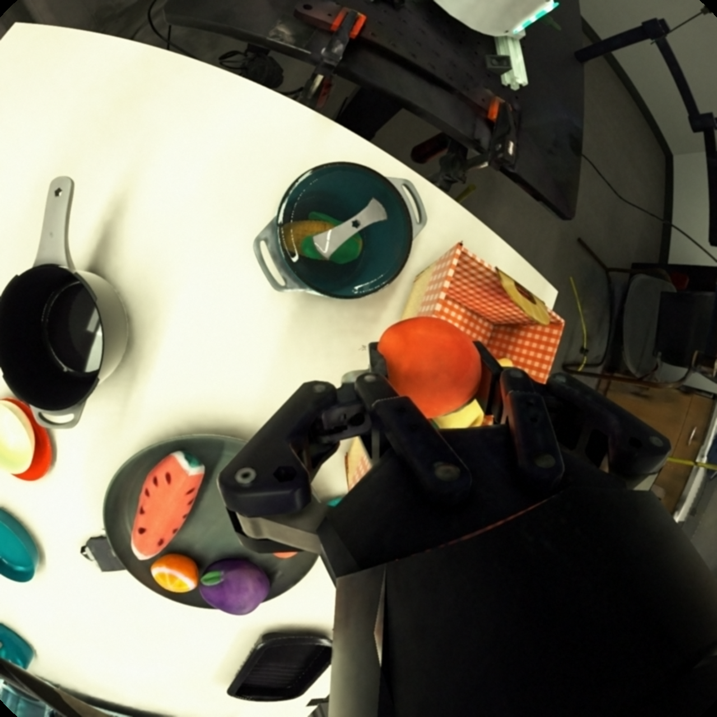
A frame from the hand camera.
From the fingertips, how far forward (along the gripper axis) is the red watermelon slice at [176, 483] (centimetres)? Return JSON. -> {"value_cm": 3.5}
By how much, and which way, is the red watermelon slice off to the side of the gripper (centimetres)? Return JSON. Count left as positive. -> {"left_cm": 19.6}
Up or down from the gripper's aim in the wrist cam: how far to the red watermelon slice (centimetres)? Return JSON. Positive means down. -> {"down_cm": 13.9}
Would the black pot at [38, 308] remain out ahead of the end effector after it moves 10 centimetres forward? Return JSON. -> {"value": false}
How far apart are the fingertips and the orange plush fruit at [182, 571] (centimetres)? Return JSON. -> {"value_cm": 34.7}
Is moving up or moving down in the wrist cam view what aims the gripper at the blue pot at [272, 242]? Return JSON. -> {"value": "up"}
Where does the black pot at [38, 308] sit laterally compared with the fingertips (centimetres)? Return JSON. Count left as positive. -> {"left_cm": 34.1}
